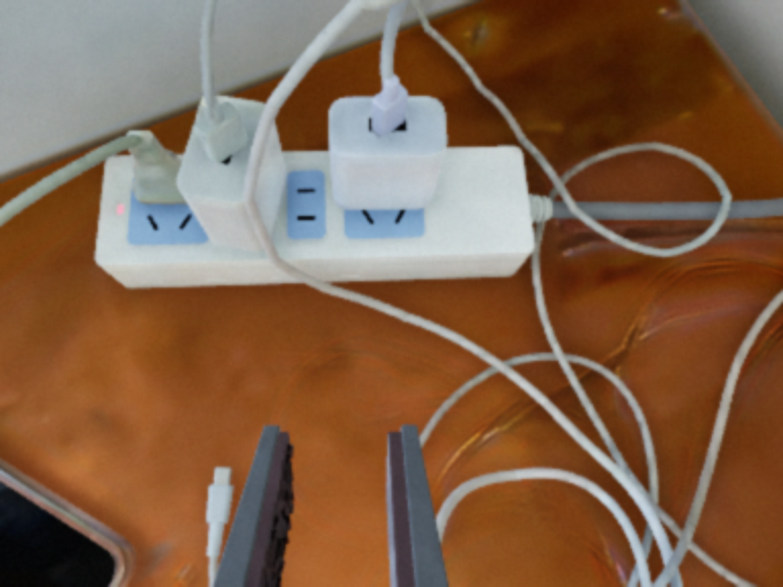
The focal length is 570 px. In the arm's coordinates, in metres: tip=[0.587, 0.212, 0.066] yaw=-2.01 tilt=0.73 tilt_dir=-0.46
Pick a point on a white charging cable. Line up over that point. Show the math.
White charging cable: at (386, 49)
Going straight down, the gripper lands at: (348, 467)
Error right in the picture ≈ 0.012 m
Error up in the picture ≈ 0.120 m
Picture right, in the arm's axes = (cos(yaw), sin(yaw)) = (cos(-2.01), sin(-2.01)) = (-0.425, -0.905)
Picture up, in the arm's axes = (-sin(yaw), cos(yaw)) = (0.905, -0.425)
Move = error right × picture right + error up × picture up = 0.012 × (-0.425, -0.905) + 0.120 × (0.905, -0.425) = (0.104, -0.062) m
New position = tip + move = (0.587, 0.212) + (0.104, -0.062) = (0.691, 0.150) m
Distance to move = √(0.104² + (-0.062)²) = 0.121 m
Already lined up (within 0.02 m)? 0.121 ≥ 0.02, so no
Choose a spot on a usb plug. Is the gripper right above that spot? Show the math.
Usb plug: at (233, 137)
Going straight down, the gripper lands at: (348, 467)
Error right in the picture ≈ -0.037 m
Error up in the picture ≈ 0.103 m
Picture right, in the arm's axes = (cos(yaw), sin(yaw)) = (cos(-2.01), sin(-2.01)) = (-0.425, -0.905)
Picture up, in the arm's axes = (-sin(yaw), cos(yaw)) = (0.905, -0.425)
Move = error right × picture right + error up × picture up = -0.037 × (-0.425, -0.905) + 0.103 × (0.905, -0.425) = (0.109, -0.010) m
New position = tip + move = (0.587, 0.212) + (0.109, -0.010) = (0.696, 0.202) m
Distance to move = √(0.109² + (-0.010)²) = 0.109 m
Lined up (within 0.02 m)? 0.109 ≥ 0.02, so no
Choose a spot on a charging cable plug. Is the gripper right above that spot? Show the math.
Charging cable plug: at (219, 486)
Going straight down, the gripper lands at: (348, 467)
Error right in the picture ≈ -0.053 m
Error up in the picture ≈ -0.008 m
Picture right, in the arm's axes = (cos(yaw), sin(yaw)) = (cos(-2.01), sin(-2.01)) = (-0.425, -0.905)
Picture up, in the arm's axes = (-sin(yaw), cos(yaw)) = (0.905, -0.425)
Move = error right × picture right + error up × picture up = -0.053 × (-0.425, -0.905) + (-0.008) × (0.905, -0.425) = (0.015, 0.051) m
New position = tip + move = (0.587, 0.212) + (0.015, 0.051) = (0.602, 0.263) m
Distance to move = √(0.015² + 0.051²) = 0.053 m
Lined up (within 0.02 m)? 0.053 ≥ 0.02, so no
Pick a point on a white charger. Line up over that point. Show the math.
White charger: at (372, 174)
Going straight down, the gripper lands at: (348, 467)
Error right in the picture ≈ 0.009 m
Error up in the picture ≈ 0.103 m
Picture right, in the arm's axes = (cos(yaw), sin(yaw)) = (cos(-2.01), sin(-2.01)) = (-0.425, -0.905)
Picture up, in the arm's axes = (-sin(yaw), cos(yaw)) = (0.905, -0.425)
Move = error right × picture right + error up × picture up = 0.009 × (-0.425, -0.905) + 0.103 × (0.905, -0.425) = (0.089, -0.052) m
New position = tip + move = (0.587, 0.212) + (0.089, -0.052) = (0.676, 0.160) m
Distance to move = √(0.089² + (-0.052)²) = 0.103 m
Already lined up (within 0.02 m)? 0.103 ≥ 0.02, so no
